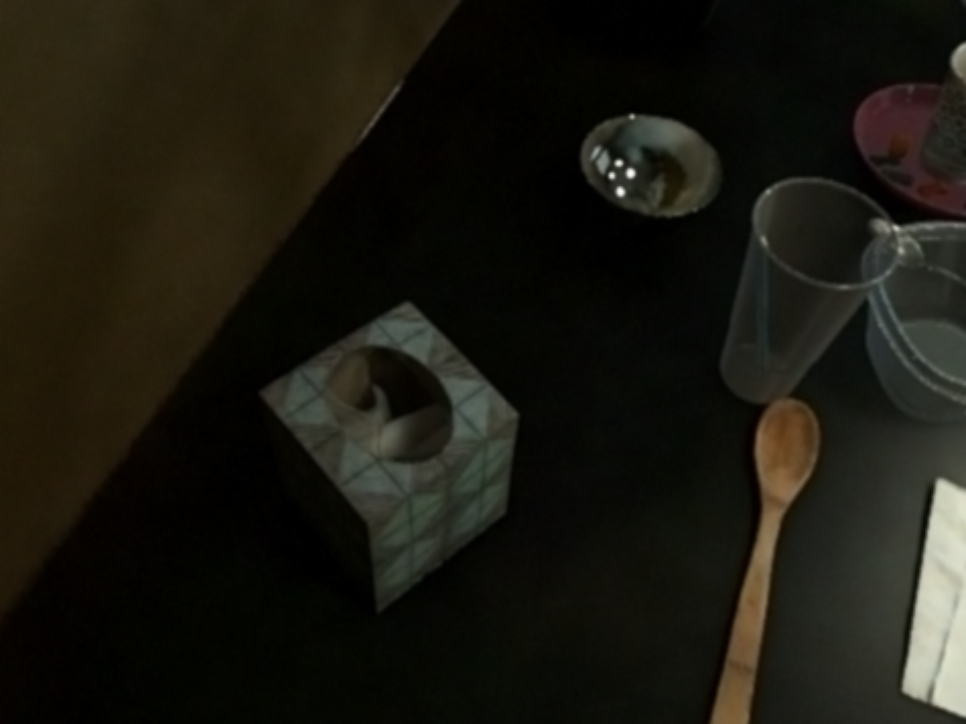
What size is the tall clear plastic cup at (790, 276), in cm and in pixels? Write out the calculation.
True size ~ 16.8 cm
Endpoints: (720, 360), (860, 193)
Size in pixels = sqrt((860 - 720)**2 + (360 - 193)**2) = 218 px
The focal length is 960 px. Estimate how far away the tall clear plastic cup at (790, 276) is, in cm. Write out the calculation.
Depth = focal length * true size / size in pixels = 960 * 16.8 / 218 = 74.0 cm
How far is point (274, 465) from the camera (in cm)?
68.0
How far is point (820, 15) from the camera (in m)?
1.091
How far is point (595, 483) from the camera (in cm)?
69.3
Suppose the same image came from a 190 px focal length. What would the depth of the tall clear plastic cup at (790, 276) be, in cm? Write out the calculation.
Depth = focal length * true size / size in pixels = 190 * 16.8 / 218 = 14.6 cm
